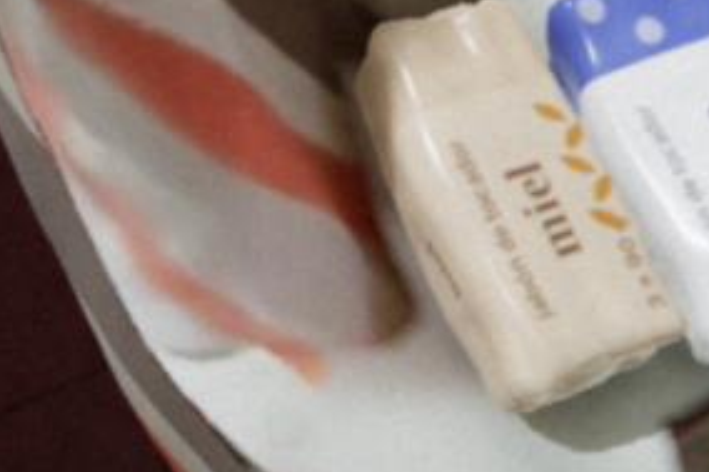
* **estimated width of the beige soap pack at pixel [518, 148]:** 47 mm
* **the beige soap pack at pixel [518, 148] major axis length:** 91 mm
